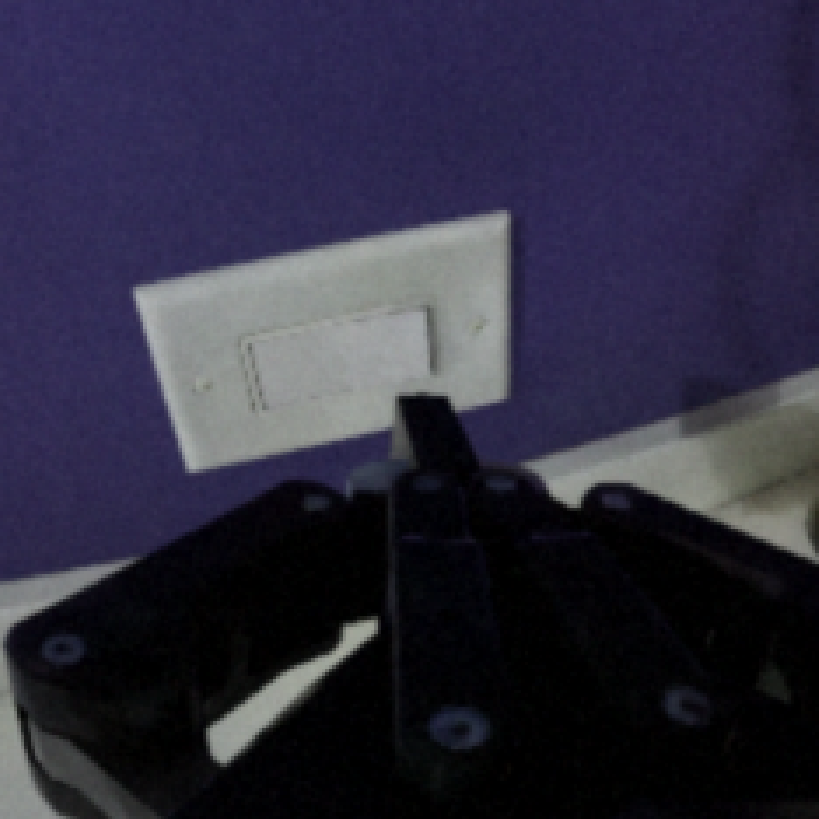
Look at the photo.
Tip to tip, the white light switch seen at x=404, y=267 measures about 12 centimeters.
